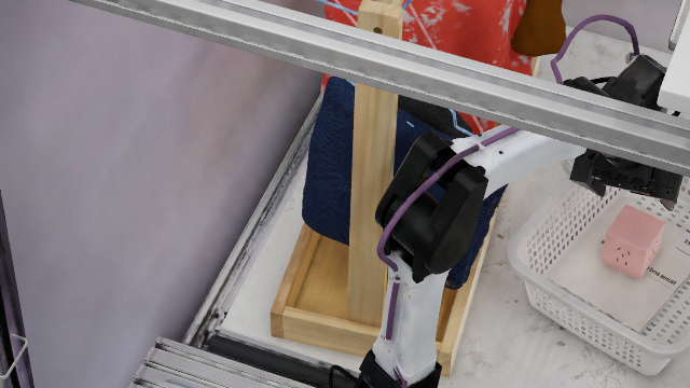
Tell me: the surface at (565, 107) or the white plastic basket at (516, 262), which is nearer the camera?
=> The surface at (565, 107).
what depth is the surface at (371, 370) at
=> 219 cm.
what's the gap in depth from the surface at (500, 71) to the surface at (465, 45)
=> 98 cm.
